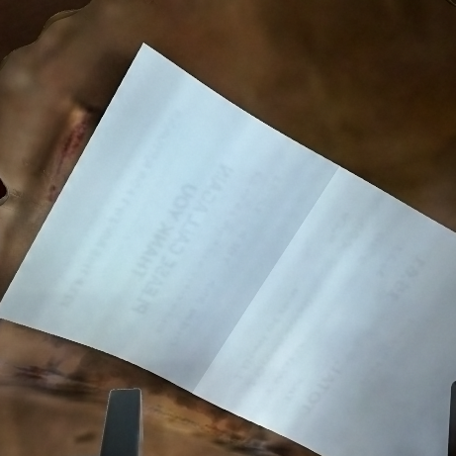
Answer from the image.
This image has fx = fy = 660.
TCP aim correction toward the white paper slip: Right 1.5 centimetres / up 2.6 centimetres
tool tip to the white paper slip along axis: 3.3 centimetres
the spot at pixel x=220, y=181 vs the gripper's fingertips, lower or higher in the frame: Higher
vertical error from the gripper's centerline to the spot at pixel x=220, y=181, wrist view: Up 5.3 centimetres
